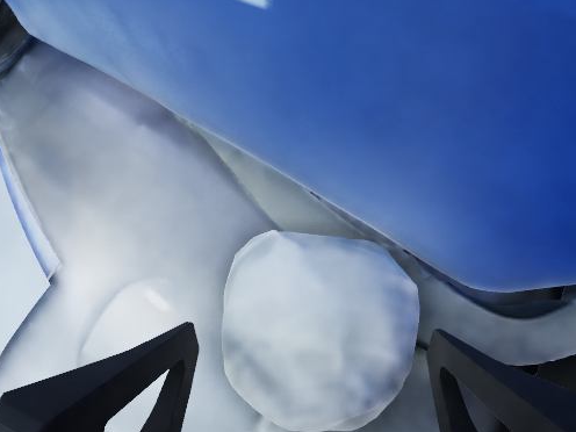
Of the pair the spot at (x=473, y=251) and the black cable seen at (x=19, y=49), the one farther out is the black cable seen at (x=19, y=49).
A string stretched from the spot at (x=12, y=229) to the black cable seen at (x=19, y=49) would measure 20.3 centimetres.
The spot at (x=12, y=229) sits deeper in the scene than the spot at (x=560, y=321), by 5.0 centimetres.
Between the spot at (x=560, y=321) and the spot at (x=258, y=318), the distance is 13.9 centimetres.
